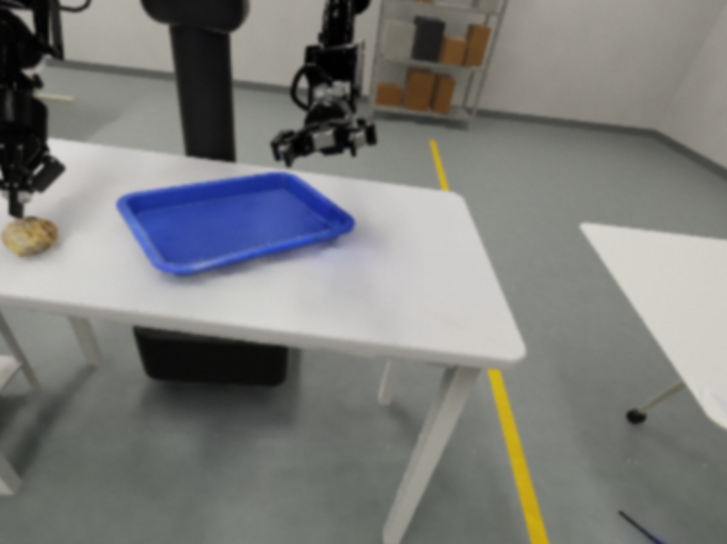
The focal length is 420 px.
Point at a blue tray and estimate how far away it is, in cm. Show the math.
Position in the image: (198, 227)
Endpoints: (135, 237), (340, 207)
Size in pixels = √((340 − 135)² + (237 − 207)²) = 207 px
Actual size ≈ 38.1 cm
Distance from the camera = focal length × actual size ÷ size in pixels = 420 × 38.1 ÷ 207 = 77.3 cm
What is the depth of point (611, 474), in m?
1.372
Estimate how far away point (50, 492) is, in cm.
114.2
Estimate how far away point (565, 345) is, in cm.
184.3
